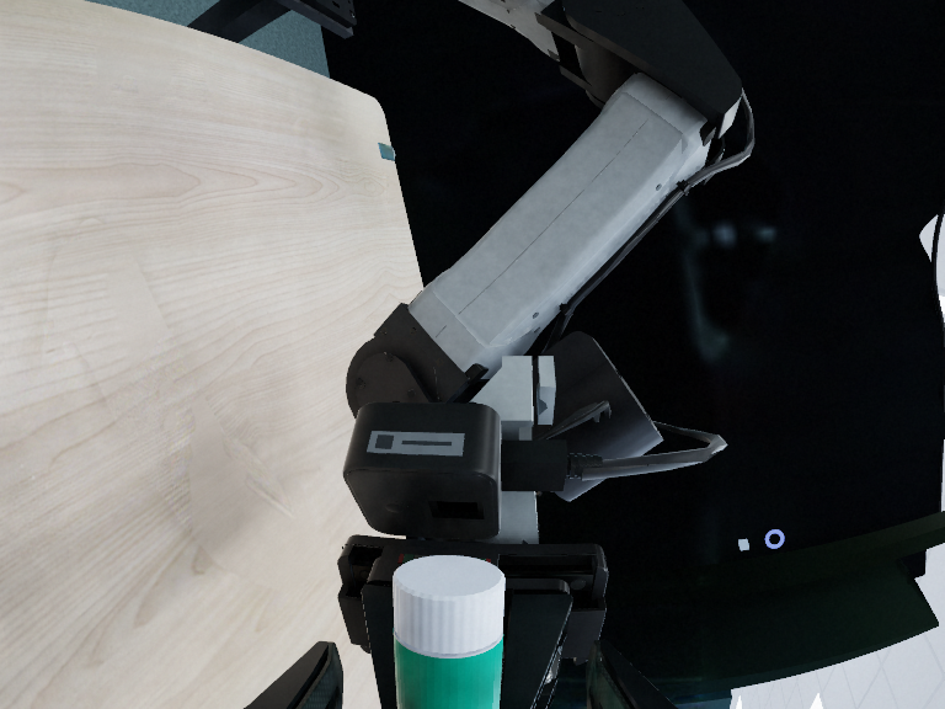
Query: How far is the spot at <190, 513> displaced sideways from the gripper fingers in millimeters?
Result: 160 mm left
Query: Say whether the spot at <463, 564> is less than 20 mm from the pincer tips. Yes or no?
Result: no
Query: How much does the wrist need to advance for the fingertips to be even with the spot at <190, 513> in millimeters?
Result: 115 mm
